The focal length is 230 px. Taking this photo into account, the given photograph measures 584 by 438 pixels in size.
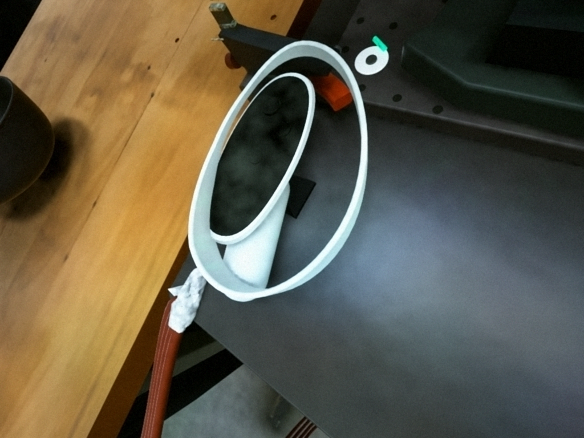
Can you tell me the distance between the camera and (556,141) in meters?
0.12

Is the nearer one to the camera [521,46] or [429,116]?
[521,46]

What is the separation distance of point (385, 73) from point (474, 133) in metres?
0.07

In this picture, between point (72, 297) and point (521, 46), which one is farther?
point (72, 297)

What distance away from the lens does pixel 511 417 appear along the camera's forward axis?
109mm

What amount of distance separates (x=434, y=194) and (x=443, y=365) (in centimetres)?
9.6

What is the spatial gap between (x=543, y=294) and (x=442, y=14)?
0.532 ft

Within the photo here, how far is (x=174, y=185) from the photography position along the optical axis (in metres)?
0.23

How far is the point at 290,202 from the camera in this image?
160 millimetres

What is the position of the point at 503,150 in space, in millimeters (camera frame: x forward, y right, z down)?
(133, 125, -40)

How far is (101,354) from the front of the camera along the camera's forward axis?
0.21m

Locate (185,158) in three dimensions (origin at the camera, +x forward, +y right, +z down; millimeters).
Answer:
(233, -110, -62)

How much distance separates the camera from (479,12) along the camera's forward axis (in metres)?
0.12

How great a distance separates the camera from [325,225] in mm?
158

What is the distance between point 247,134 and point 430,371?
171 millimetres

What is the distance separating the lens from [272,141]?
13.2 centimetres

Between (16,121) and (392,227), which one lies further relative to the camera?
(16,121)
